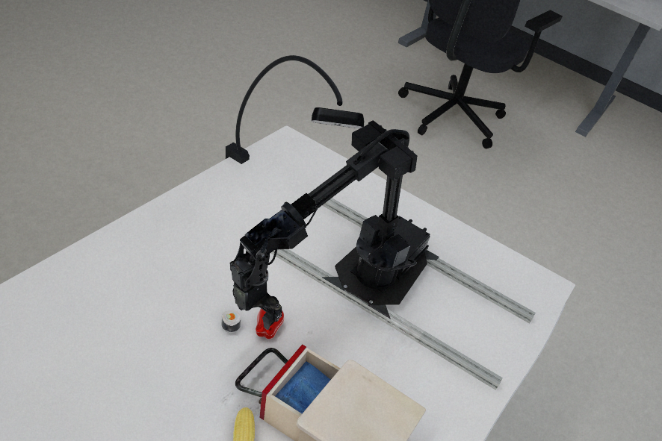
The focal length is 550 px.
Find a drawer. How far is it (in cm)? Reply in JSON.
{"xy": [284, 413], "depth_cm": 89.1}
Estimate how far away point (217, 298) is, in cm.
109.9
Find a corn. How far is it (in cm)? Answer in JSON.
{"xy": [246, 424], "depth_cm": 90.0}
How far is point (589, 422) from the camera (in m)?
1.95
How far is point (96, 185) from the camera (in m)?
2.23
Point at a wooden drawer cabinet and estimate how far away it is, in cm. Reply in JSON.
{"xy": [371, 421], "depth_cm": 87.1}
